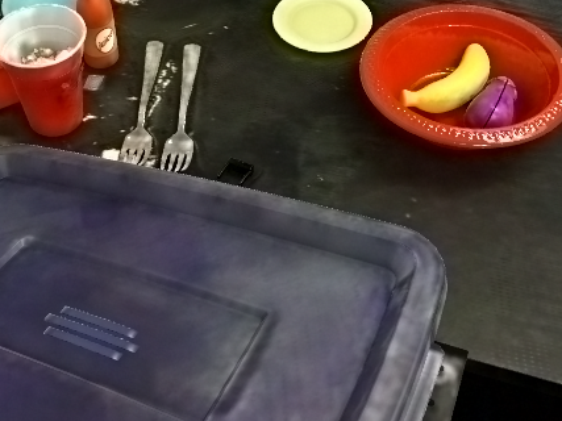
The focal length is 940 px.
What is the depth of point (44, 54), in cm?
81.0
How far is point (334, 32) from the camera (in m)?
0.908
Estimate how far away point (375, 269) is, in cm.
57.5
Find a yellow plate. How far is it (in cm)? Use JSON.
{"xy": [348, 16], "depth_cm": 92.2}
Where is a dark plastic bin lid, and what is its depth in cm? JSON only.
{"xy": [103, 353], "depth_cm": 54.4}
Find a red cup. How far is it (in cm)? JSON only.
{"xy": [62, 120], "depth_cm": 82.2}
